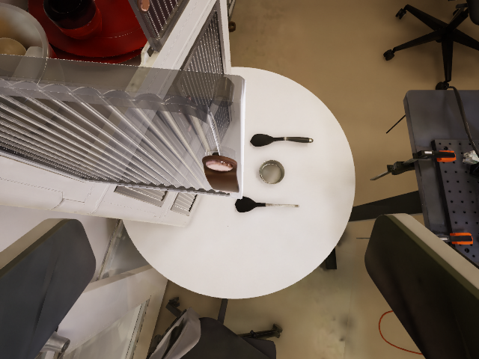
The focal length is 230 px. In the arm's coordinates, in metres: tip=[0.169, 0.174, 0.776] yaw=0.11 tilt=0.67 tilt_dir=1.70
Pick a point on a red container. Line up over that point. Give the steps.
Red container: at (81, 34)
Where the gripper would land: (241, 231)
Offset right in the picture ≈ -0.234 m
Offset up in the picture ≈ 0.279 m
Picture right, in the arm's axes = (cos(yaw), sin(yaw)) = (cos(0.11), sin(0.11)) = (0.994, 0.110)
Picture up, in the arm's axes = (-sin(yaw), cos(yaw)) = (-0.110, 0.994)
Move = offset right × picture right + offset up × picture up = -0.234 × (0.994, 0.110) + 0.279 × (-0.110, 0.994) = (-0.263, 0.252) m
New position = tip + move = (0.169, 0.174) + (-0.263, 0.252) = (-0.094, 0.426) m
Distance to move = √((-0.263)² + 0.252²) = 0.364 m
Lined up before the move (within 0.02 m)? 0.364 ≥ 0.02, so no
